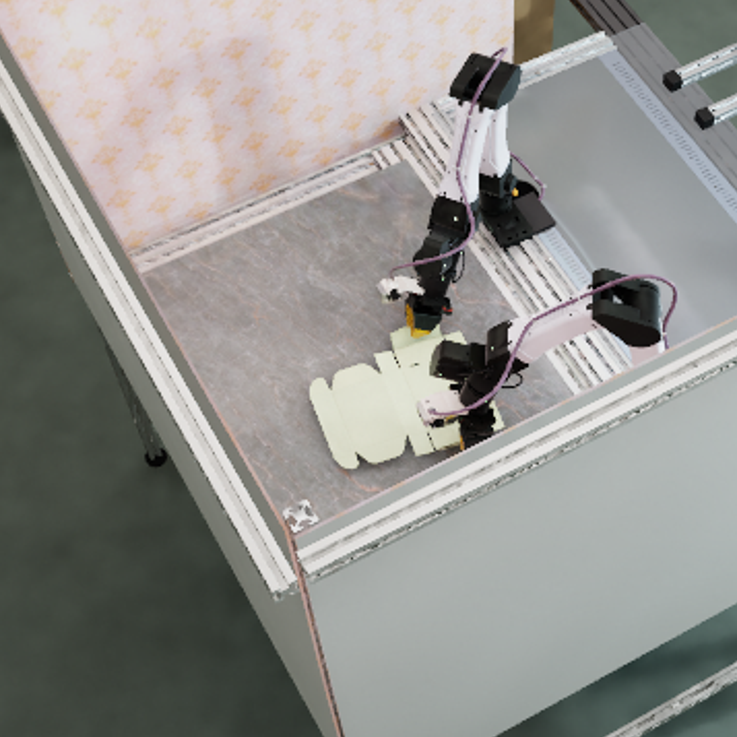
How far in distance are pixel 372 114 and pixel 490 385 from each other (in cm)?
82.2

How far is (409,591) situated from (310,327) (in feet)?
3.599

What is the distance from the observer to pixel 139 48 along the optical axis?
2697mm

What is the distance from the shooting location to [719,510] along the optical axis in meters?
2.182

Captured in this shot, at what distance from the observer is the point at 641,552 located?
2153 millimetres

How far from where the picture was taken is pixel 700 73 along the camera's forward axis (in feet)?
10.314

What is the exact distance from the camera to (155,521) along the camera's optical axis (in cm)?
355.4

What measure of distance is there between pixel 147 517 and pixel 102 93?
117.9cm

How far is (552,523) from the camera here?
1910 millimetres

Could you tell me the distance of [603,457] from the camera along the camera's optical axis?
1.832 metres

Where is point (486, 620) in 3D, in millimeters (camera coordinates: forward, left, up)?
(2057, -164, -353)

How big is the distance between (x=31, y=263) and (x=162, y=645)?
1163 millimetres

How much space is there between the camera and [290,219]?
3.023 meters

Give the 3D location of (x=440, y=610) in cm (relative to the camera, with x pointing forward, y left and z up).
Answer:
(194.8, -9.5, -32.0)

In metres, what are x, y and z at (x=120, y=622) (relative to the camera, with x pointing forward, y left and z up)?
(3.417, 0.563, -0.581)

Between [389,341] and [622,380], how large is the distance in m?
1.182

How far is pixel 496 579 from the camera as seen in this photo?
77.21 inches
